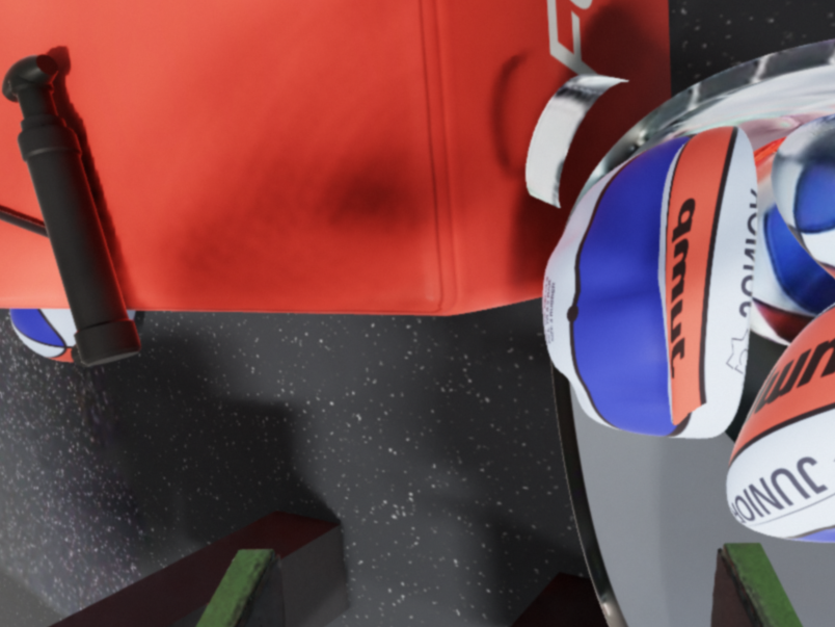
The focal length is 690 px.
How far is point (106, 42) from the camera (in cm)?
46.1
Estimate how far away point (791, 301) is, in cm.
44.7
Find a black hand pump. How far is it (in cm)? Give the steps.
Position in the image: (99, 305)
Edge pixels: (19, 60), (109, 361)
Span in the image = sqrt((109 - 19)^2 + (361 - 60)^2) = 314 px
Actual span ≈ 21.3 cm
Distance = focal length * actual span / span in the image = 690 * 21.3 / 314 = 46.8 cm
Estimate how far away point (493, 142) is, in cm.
39.5
